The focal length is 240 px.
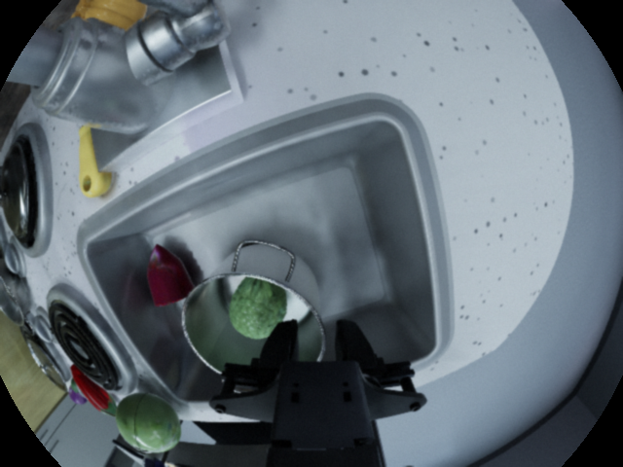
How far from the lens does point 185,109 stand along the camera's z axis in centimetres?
8.3

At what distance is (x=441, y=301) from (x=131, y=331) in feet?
0.75

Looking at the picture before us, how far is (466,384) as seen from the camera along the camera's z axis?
2.901ft

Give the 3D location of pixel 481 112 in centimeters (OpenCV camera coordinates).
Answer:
(9.8, -7.0, 9.8)

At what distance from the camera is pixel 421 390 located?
869mm

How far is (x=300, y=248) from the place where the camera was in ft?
0.61

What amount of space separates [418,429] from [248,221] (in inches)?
63.62

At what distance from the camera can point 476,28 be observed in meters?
0.08

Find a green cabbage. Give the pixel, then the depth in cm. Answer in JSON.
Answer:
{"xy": [123, 412], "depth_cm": 11.0}

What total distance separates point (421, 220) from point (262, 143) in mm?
88

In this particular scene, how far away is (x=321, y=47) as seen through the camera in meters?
0.09

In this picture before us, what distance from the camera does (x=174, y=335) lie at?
0.18 meters

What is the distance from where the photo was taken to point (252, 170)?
12.8 cm

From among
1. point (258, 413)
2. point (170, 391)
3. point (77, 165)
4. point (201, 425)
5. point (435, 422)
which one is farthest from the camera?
point (435, 422)

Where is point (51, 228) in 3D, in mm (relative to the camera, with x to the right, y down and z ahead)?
(-223, -5, 112)

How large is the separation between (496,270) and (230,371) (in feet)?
0.58

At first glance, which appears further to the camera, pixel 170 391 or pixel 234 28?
pixel 170 391

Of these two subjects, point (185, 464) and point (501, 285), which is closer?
point (501, 285)
